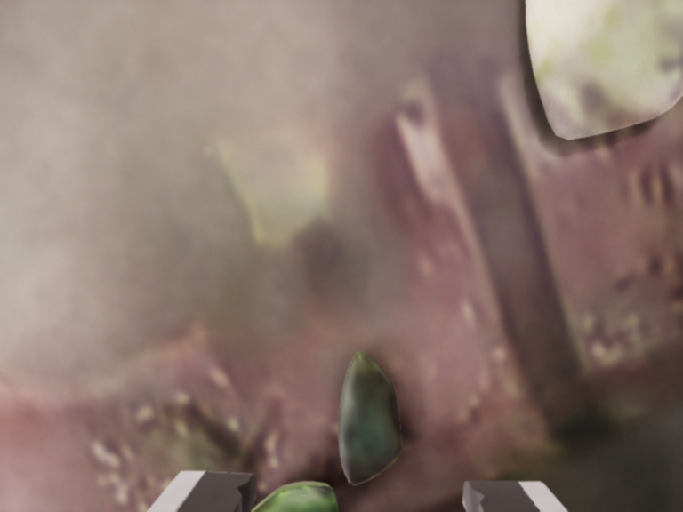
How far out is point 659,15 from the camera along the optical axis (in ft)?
0.404

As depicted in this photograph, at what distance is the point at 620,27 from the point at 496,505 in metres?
0.137

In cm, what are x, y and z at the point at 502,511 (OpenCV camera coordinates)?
(2.7, 4.3, 6.9)

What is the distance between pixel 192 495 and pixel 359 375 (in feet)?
0.259

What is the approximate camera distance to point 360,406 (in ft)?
0.474

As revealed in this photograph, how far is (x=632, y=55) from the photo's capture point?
0.124 metres

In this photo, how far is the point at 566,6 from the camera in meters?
0.125

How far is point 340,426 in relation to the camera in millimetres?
147

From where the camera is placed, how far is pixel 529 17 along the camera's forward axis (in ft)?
0.428

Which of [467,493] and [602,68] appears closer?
[467,493]

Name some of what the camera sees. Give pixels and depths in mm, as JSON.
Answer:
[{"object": "pepper scrap", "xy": [365, 419], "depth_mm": 145}]

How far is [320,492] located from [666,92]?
0.581 feet

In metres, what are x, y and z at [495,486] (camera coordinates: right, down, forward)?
(0.029, 0.043, 0.077)

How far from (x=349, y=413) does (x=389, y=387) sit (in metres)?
0.018

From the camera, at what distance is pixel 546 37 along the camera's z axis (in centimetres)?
12.8

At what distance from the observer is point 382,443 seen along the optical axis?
14.5 cm

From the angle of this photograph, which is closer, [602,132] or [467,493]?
[467,493]

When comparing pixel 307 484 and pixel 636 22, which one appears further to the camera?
pixel 307 484
